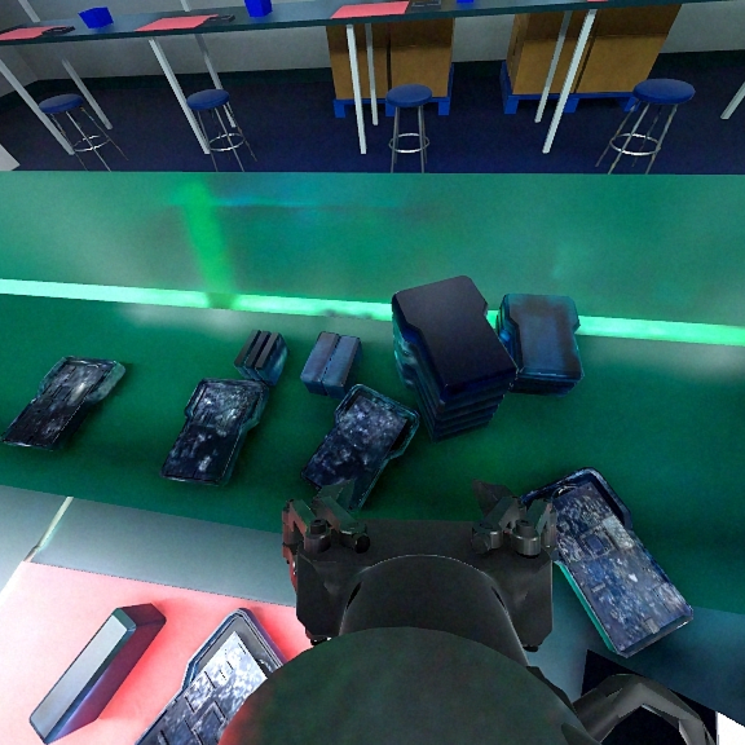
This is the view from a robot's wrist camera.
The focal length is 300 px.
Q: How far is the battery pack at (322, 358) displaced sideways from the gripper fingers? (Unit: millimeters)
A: left: 119
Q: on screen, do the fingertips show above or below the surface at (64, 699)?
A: above
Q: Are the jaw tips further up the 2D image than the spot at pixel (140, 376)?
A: no
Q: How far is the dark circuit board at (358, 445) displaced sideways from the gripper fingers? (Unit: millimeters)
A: left: 62
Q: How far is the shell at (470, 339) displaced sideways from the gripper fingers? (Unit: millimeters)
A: right: 61
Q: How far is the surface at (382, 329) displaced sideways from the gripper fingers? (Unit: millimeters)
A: left: 42
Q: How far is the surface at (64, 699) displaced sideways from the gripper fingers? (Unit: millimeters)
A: left: 287
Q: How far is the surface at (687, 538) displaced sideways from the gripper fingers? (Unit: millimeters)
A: right: 298
